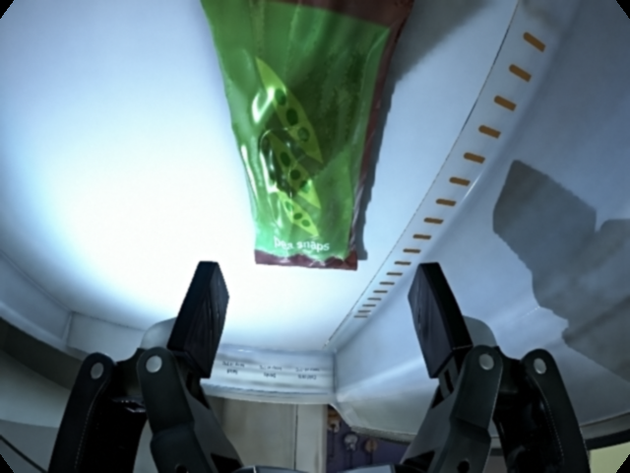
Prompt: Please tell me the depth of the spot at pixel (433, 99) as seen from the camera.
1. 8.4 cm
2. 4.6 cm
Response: 1

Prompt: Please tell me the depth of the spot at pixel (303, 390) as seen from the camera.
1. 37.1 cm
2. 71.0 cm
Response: 1

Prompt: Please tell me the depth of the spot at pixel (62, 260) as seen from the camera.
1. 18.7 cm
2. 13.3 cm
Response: 1

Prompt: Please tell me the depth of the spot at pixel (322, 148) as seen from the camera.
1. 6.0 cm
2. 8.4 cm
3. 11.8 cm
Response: 2

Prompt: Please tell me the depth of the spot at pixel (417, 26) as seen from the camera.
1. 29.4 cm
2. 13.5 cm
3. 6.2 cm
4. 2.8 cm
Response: 3

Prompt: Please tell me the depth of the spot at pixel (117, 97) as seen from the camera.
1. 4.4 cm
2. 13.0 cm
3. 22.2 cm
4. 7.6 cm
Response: 4

